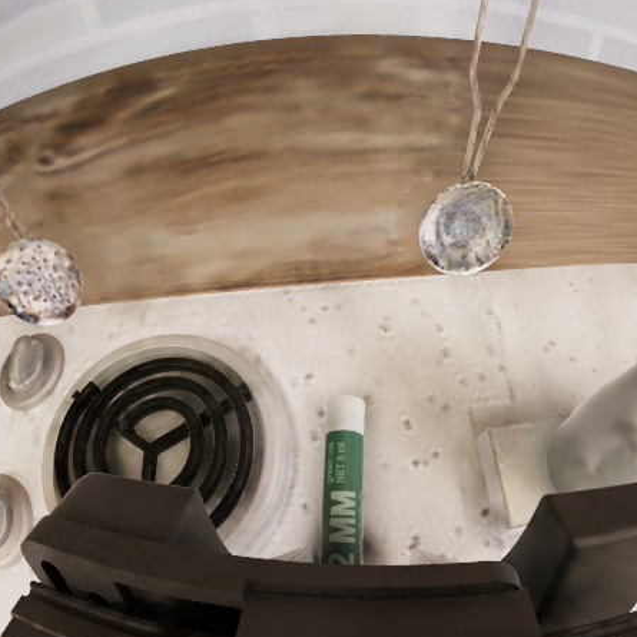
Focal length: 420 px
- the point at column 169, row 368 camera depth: 0.196 meters.
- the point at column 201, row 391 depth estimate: 0.184 meters.
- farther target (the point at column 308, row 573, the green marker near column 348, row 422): The green marker near column 348, row 422.
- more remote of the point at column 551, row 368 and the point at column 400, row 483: The point at column 551, row 368.
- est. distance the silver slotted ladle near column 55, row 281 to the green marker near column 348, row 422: 0.152 meters.
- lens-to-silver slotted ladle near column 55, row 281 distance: 0.172 meters.
